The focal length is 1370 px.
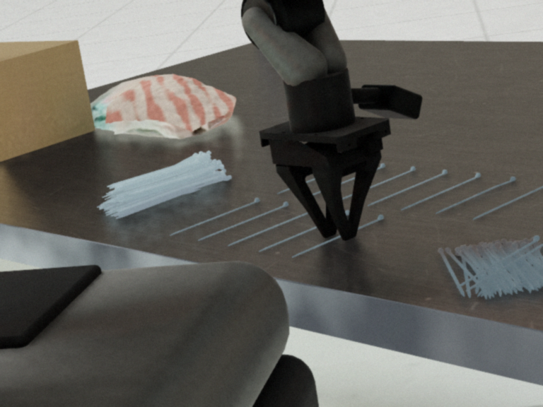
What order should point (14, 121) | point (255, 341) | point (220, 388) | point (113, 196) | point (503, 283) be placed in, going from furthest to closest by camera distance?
point (14, 121)
point (113, 196)
point (503, 283)
point (255, 341)
point (220, 388)

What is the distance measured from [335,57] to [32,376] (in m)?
0.43

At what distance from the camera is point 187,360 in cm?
84.7

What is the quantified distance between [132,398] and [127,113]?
3.338ft

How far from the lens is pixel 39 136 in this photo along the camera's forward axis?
5.822 ft

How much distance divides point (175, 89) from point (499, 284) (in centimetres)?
81.1

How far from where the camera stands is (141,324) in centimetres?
90.6

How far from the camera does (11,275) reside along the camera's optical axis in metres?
1.04

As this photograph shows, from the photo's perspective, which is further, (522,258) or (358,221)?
(358,221)

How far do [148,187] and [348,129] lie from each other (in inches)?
13.04

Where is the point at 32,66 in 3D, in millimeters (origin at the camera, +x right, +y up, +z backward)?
(-308, 177, -1760)

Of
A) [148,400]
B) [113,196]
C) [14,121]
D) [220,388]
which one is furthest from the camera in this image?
[14,121]

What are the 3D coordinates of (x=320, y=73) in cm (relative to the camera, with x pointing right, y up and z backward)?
(4.1, 10.9, -114.1)

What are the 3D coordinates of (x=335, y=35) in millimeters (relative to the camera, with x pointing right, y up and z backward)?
(55, 144, -1168)

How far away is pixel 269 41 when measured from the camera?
1139 mm

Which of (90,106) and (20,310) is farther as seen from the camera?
(90,106)

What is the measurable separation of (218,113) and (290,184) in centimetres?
55.0

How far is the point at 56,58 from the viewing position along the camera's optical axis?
178.5 cm

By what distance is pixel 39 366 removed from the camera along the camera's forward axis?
0.86 meters

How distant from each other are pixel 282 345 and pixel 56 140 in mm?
868

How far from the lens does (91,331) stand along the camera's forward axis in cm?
90.7

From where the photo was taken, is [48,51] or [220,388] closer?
[220,388]

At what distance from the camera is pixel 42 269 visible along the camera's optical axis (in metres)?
1.04
